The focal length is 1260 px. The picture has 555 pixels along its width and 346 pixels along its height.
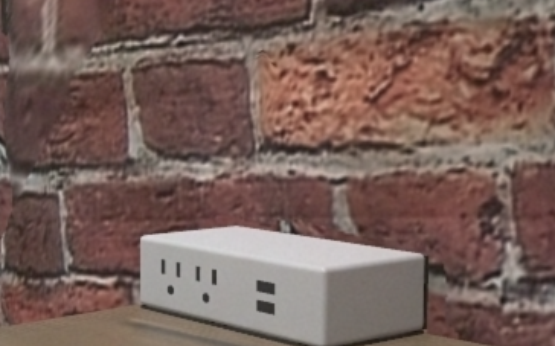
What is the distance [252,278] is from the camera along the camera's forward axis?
0.616 metres

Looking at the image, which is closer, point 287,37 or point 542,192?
point 542,192

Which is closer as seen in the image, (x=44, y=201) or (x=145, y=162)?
(x=145, y=162)

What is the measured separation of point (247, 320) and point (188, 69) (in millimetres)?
192

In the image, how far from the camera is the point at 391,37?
67.3 cm

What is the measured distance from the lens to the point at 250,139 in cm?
73.3

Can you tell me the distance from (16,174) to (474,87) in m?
0.345

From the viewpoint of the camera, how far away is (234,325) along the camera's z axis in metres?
0.628

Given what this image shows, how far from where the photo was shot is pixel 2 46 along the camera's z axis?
0.841 meters

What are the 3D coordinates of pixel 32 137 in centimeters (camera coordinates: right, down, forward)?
(-16.3, -2.3, 83.2)

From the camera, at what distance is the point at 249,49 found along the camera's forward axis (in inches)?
28.54

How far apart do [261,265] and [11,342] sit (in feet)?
0.411

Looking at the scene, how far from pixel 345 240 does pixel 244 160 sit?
80mm

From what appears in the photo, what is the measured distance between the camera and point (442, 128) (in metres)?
0.669

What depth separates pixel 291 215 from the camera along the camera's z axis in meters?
0.716

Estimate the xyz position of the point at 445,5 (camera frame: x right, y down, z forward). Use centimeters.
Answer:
(8.6, -8.6, 65.3)
